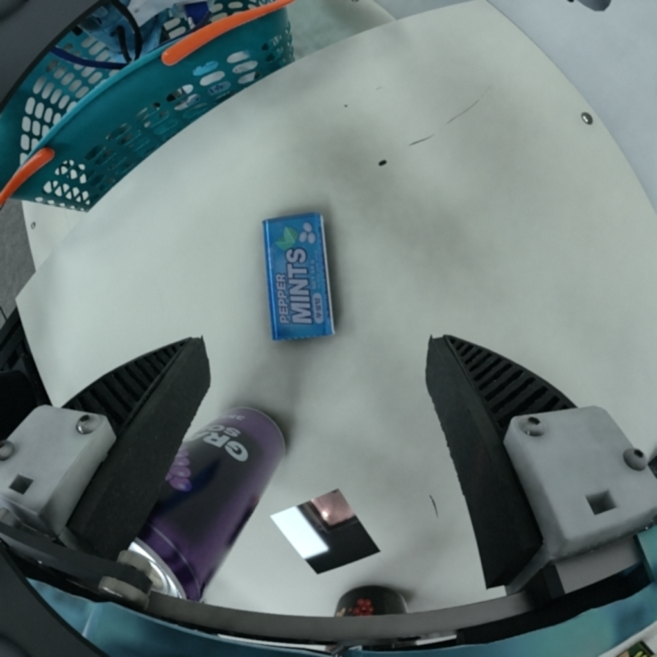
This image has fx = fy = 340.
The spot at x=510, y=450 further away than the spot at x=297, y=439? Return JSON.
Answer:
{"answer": false}
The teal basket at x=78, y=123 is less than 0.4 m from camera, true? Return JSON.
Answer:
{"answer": true}
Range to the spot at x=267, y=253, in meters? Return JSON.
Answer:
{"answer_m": 0.206}
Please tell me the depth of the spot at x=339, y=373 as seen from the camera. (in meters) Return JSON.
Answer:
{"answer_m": 0.227}
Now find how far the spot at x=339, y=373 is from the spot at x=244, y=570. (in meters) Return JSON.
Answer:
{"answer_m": 0.203}
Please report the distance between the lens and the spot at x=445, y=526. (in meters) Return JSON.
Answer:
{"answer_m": 0.223}
